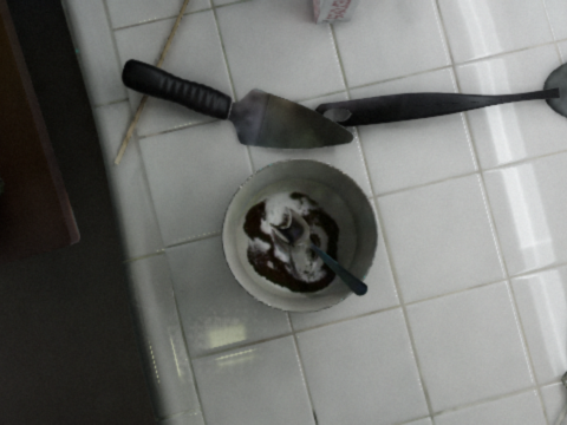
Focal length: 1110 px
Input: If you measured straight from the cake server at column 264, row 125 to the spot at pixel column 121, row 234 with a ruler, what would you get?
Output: ~17.7 centimeters
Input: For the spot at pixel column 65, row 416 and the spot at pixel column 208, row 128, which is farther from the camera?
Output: the spot at pixel column 65, row 416
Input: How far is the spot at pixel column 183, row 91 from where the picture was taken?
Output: ~106.5 centimeters
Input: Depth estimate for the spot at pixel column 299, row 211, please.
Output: ~108.7 centimeters
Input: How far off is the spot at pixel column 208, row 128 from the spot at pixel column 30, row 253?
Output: ~26.7 centimeters
